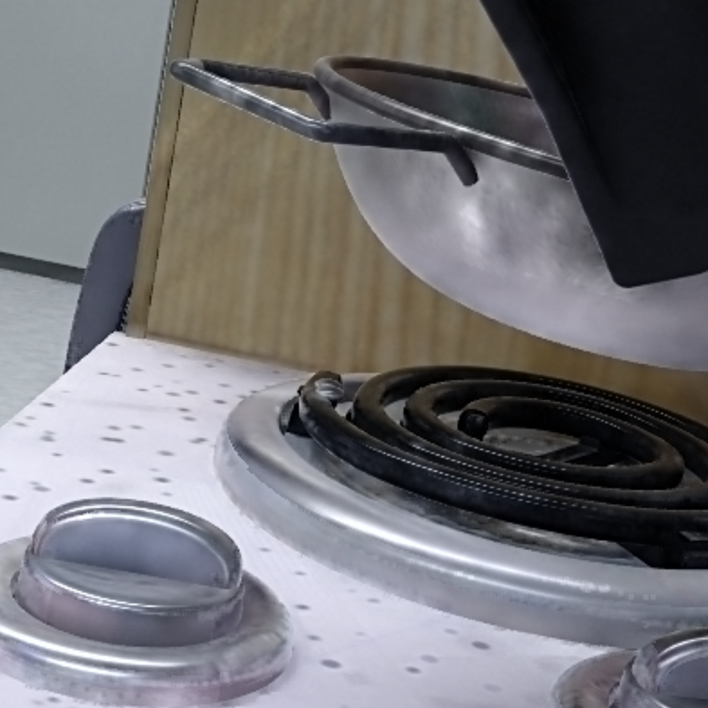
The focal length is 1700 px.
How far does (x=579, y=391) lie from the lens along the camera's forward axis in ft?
1.307

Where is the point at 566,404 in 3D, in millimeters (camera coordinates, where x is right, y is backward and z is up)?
(47, -379, -11)

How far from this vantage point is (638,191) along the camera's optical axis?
0.193 m

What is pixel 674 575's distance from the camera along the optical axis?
0.997 ft

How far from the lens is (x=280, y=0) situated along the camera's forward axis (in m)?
0.418

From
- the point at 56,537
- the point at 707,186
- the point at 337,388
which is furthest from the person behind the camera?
the point at 337,388

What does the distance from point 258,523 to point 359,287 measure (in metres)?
0.122

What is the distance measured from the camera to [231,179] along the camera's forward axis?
1.408 ft

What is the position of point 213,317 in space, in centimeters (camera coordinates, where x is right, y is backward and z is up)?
(-3.6, -43.8, 0.9)

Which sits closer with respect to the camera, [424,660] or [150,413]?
[424,660]

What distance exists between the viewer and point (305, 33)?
0.419m

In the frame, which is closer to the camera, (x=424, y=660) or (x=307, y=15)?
(x=424, y=660)

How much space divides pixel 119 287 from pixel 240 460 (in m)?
0.177

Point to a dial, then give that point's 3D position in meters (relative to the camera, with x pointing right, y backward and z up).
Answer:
(134, 593), at (-0.033, -0.252, -0.036)

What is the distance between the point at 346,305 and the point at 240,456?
0.107 metres

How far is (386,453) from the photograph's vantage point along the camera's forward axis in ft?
1.046

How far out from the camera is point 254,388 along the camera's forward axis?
41.5 cm

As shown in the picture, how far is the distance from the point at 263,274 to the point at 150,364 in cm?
3.9
